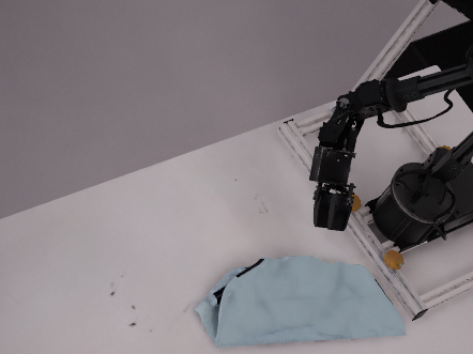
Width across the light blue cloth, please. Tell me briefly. It measures about 0.12 metres.
